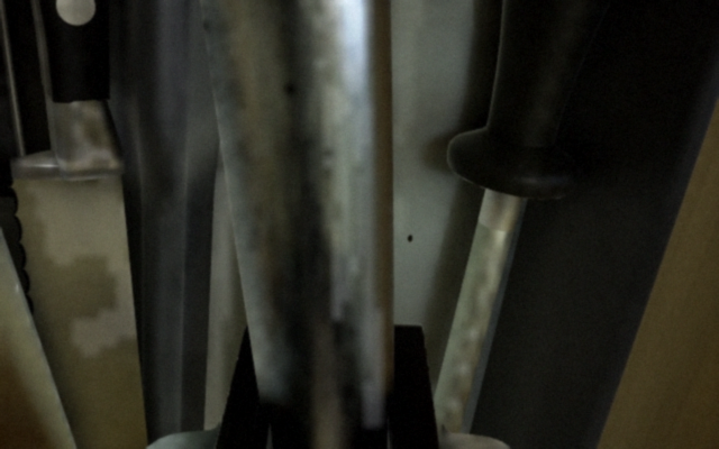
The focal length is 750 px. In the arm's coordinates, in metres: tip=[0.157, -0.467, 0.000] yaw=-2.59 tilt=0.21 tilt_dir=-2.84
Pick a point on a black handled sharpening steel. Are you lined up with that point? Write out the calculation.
Black handled sharpening steel: at (527, 127)
Where the gripper would land: (292, 215)
Gap right in the picture ~ 0.053 m
Gap up in the picture ~ 0.027 m
Picture right, in the arm's axes = (cos(yaw), sin(yaw)) = (cos(-2.59), sin(-2.59)) = (-0.852, -0.524)
Picture up, in the arm's axes = (-sin(yaw), cos(yaw)) = (0.524, -0.852)
Move = gap right * picture right + gap up * picture up = 0.053 * (-0.852, -0.524) + 0.027 * (0.524, -0.852) = (-0.031, -0.051) m
Target = tip + move = (0.157, -0.467) + (-0.031, -0.051) = (0.126, -0.518) m
Length of the move = sqrt((-0.031)**2 + (-0.051)**2) = 0.060 m
Lined up (within 0.02 m)? 0.060 >= 0.02, so no
